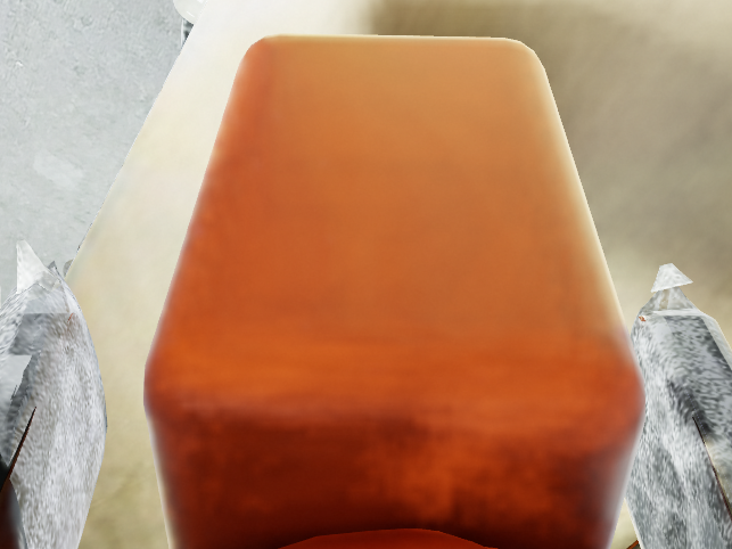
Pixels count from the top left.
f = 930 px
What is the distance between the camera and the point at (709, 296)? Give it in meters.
Around 0.239 m

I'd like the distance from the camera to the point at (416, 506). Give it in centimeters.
Around 10.4 cm

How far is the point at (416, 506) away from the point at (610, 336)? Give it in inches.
Around 1.1 in

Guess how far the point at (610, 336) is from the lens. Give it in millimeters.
Around 102 mm

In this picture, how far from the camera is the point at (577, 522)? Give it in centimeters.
Around 10.5 cm

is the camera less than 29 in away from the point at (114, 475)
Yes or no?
Yes

